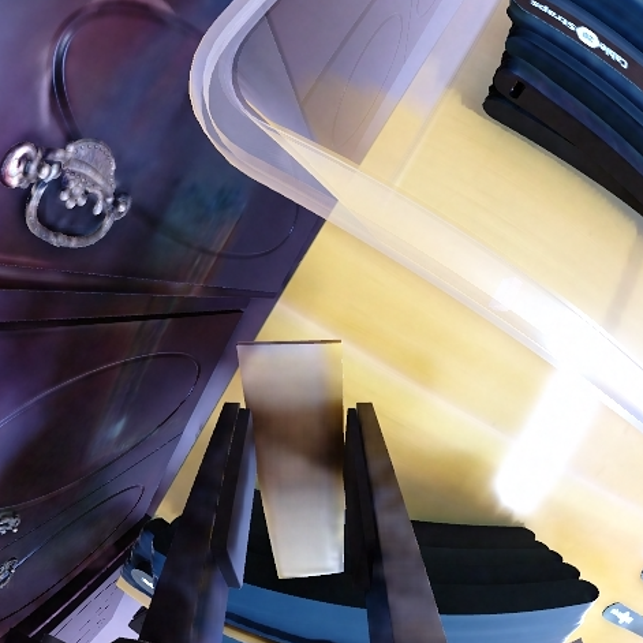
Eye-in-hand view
The distance between the lens and the flat rectangular block at pixel (299,402) is 97 mm.
Between the surface at (238,199) and the surface at (119,144), the greater distance from the camera belongs to the surface at (238,199).
Measured from the camera, the closer of the surface at (275,355) and the surface at (92,422) is the surface at (275,355).
The real-world distance between the surface at (325,522) and the surface at (174,545) is approximately 59 mm.
The camera sees the surface at (160,21) at a depth of 125 mm.
